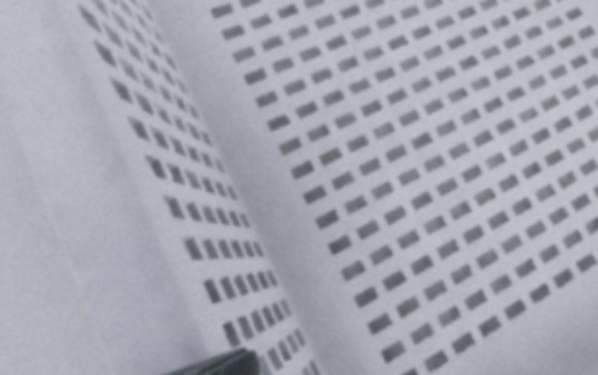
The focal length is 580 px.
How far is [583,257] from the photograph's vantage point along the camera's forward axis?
0.234 metres

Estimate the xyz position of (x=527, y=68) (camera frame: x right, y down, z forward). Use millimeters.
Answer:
(106, -54, 250)

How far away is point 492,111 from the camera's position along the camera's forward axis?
0.811 feet

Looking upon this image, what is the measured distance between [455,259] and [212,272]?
4.48 inches

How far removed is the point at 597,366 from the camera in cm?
21.8

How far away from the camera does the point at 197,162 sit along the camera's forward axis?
199mm

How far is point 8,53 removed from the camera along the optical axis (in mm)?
144

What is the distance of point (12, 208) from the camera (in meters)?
0.250

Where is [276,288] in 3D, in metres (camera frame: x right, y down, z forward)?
(-0.005, 0.034, 0.217)

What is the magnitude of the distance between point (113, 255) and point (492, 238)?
0.512ft

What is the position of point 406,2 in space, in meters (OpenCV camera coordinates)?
(0.050, -0.086, 0.258)

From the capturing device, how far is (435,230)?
24.3 centimetres

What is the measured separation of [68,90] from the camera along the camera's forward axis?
0.463ft

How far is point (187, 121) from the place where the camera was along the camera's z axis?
8.39 inches
